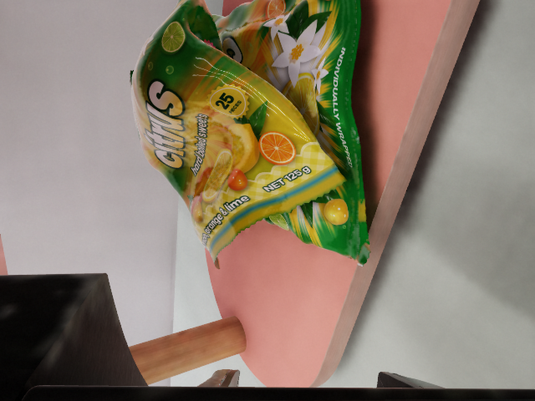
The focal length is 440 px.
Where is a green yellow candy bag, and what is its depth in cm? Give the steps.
Location: (194, 125)
Endpoints: (150, 34), (275, 215)
Size in pixels = √((275 - 150)² + (215 - 34)²) = 220 px
Physical size ≈ 10.0 cm
Distance from the camera = focal length · physical size / size in pixels = 440 · 10.0 / 220 = 20.0 cm
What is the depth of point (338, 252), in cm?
21.5
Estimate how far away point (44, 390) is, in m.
0.024
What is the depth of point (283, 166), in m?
0.189
